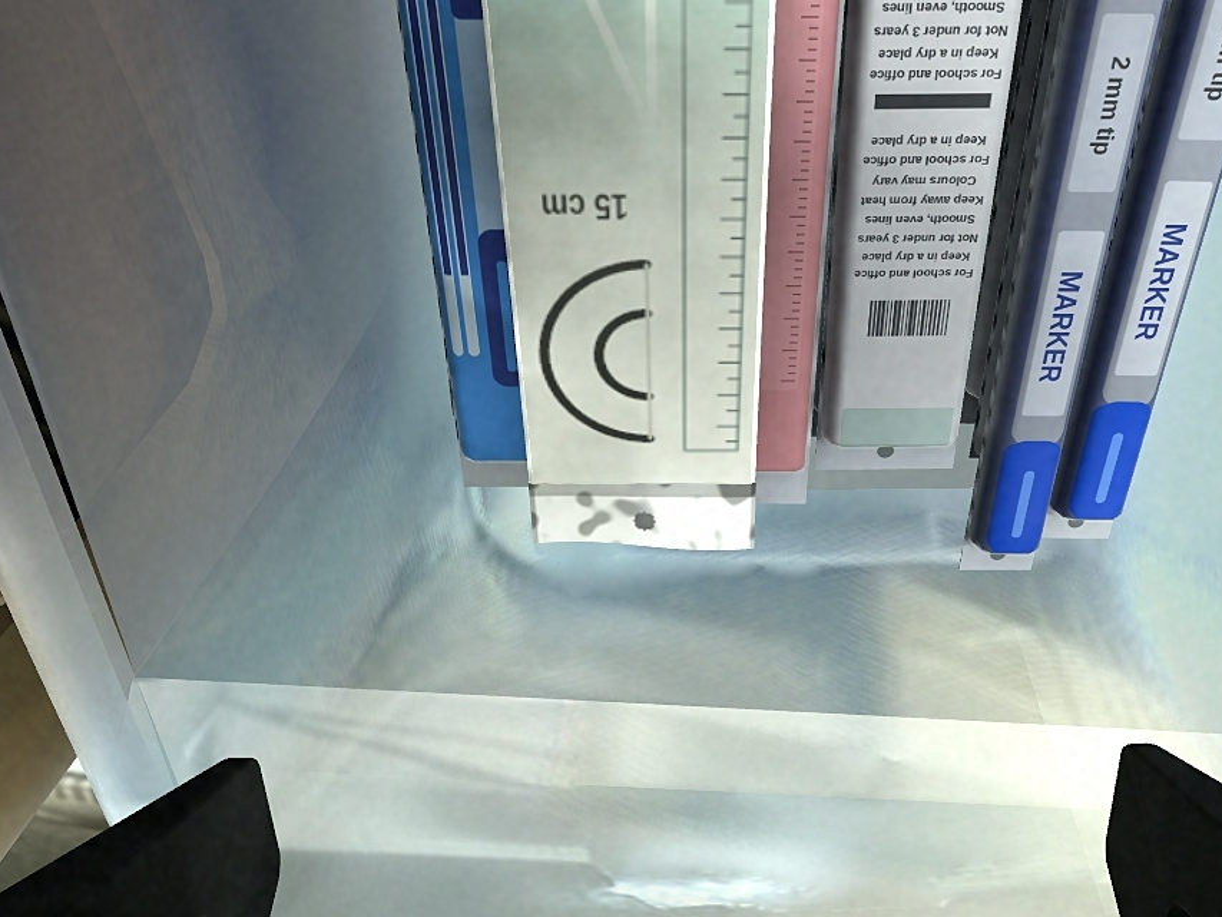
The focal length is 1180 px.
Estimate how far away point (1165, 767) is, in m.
0.103
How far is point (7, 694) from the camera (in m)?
0.207
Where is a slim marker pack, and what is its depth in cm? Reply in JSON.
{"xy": [1014, 487], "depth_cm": 35.8}
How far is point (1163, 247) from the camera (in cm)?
31.1
